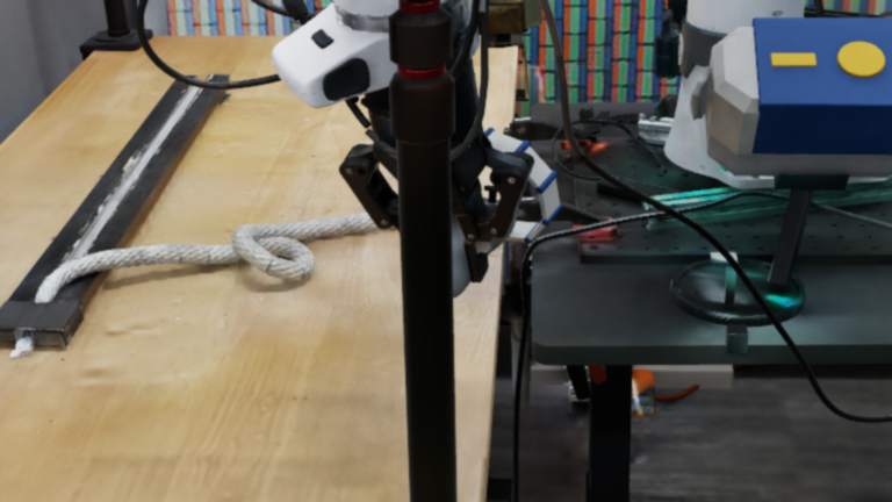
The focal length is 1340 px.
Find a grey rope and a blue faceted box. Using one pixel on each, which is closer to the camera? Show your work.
Grey rope: at (264, 250), depth: about 121.2 cm
Blue faceted box: at (769, 127), depth: about 109.6 cm
Depths: 109.6 < 121.2
Answer: blue faceted box
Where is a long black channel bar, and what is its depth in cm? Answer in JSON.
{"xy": [163, 127], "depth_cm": 156.4}
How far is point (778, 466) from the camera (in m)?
2.19
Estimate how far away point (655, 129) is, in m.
1.45
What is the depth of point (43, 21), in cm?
198.4
